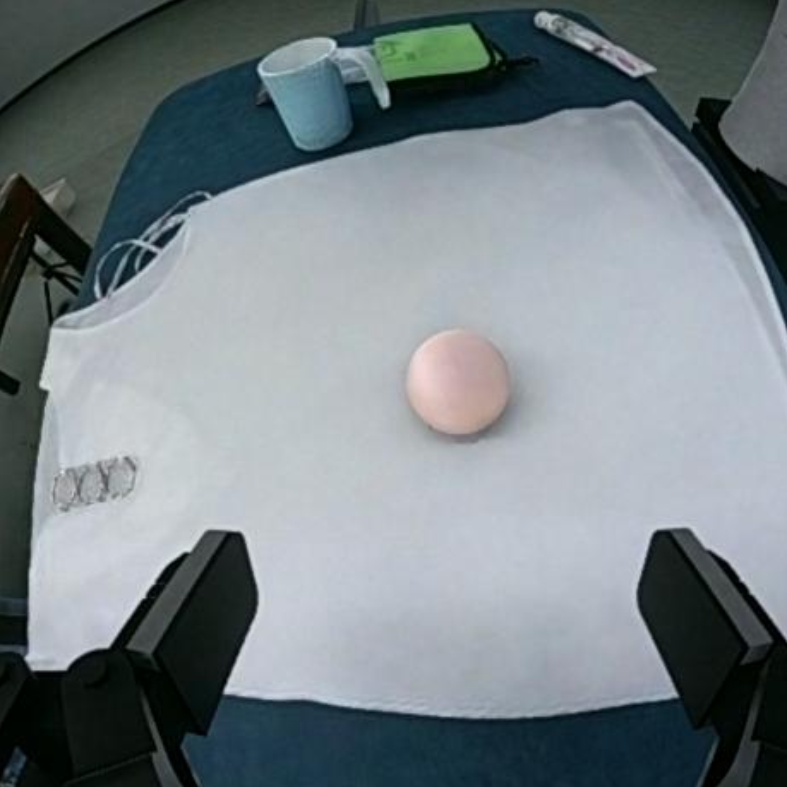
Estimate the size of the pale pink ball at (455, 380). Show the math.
Real size ≈ 5.8 cm
Endpoints: (411, 358), (503, 405)
Size in pixels = √((503 - 411)² + (405 - 358)²) = 103 px
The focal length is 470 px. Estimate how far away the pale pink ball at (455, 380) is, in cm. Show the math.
Distance = focal length · real size / size in pixels = 470 · 5.8 / 103 = 26.5 cm
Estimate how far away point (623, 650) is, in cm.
24.4
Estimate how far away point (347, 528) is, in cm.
28.5
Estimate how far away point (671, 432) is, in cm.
28.3
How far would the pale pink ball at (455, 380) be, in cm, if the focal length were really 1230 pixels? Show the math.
Distance = focal length · real size / size in pixels = 1230 · 5.8 / 103 = 69.3 cm
